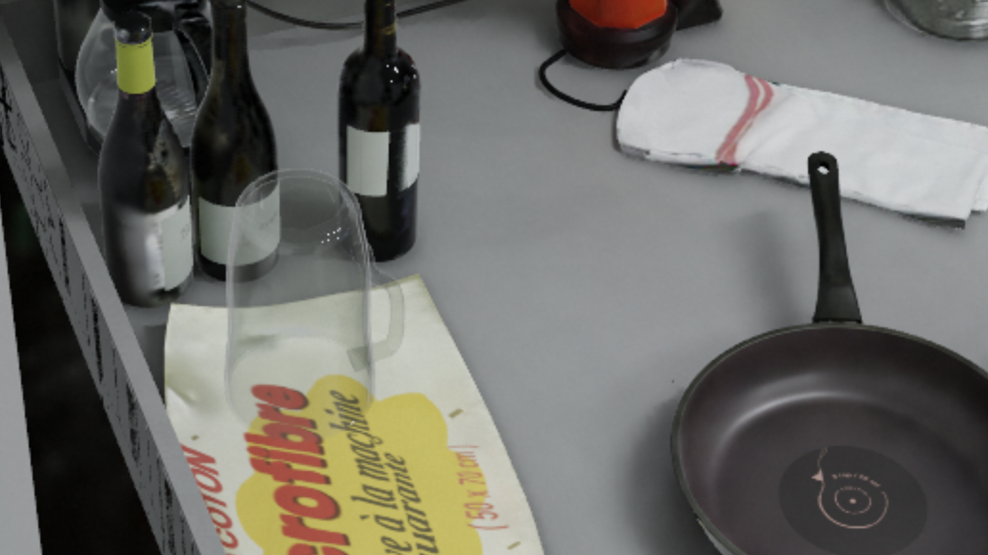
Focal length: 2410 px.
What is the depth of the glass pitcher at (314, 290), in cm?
211.7
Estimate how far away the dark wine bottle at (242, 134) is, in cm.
209.4
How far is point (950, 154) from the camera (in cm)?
235.9
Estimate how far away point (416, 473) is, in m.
2.02
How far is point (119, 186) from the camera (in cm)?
208.8
